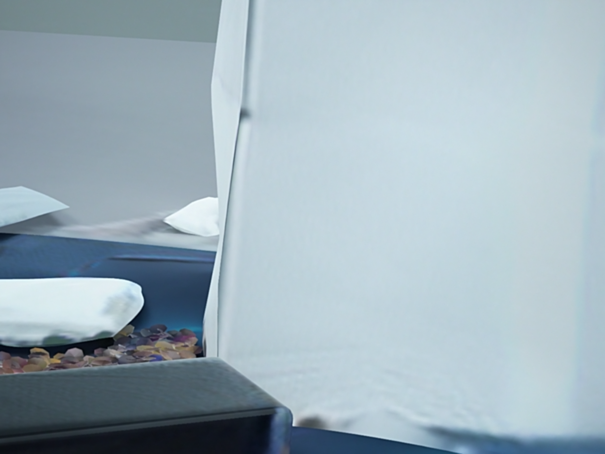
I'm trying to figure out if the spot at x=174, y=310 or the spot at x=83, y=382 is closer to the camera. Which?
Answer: Closer: the spot at x=83, y=382
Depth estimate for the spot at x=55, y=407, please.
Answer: 44.0 cm from the camera.
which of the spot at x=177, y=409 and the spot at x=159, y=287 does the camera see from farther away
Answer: The farther one is the spot at x=159, y=287.
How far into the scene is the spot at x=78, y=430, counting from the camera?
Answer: Looks like 42.4 cm.
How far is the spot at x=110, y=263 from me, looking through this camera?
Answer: It's about 81.6 cm away.
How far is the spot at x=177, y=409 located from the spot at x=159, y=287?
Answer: Just about 33.3 cm.
